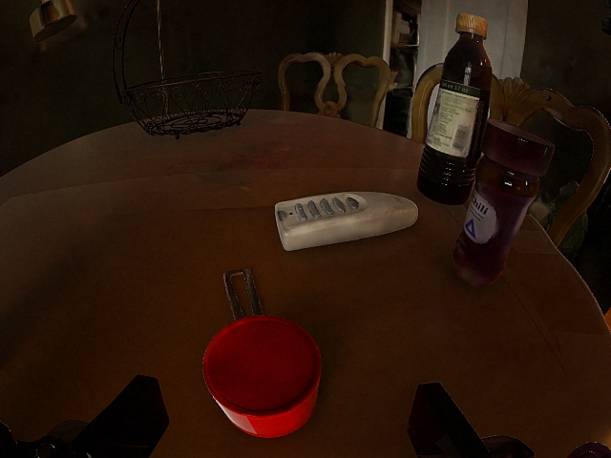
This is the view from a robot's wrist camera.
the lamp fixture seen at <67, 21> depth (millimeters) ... 606
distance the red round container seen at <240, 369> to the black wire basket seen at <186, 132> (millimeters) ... 470
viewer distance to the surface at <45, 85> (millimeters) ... 771
